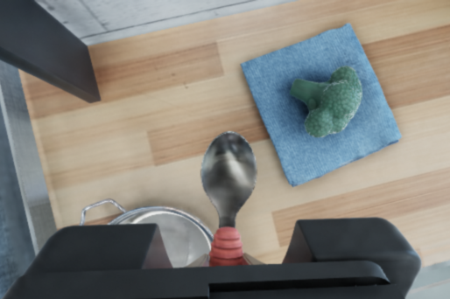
- Determine the displacement, expressed in the gripper frame, that brings the fingertips to the green vegetable. I need it in mm.
- 75 mm to the right; 68 mm up; 79 mm forward
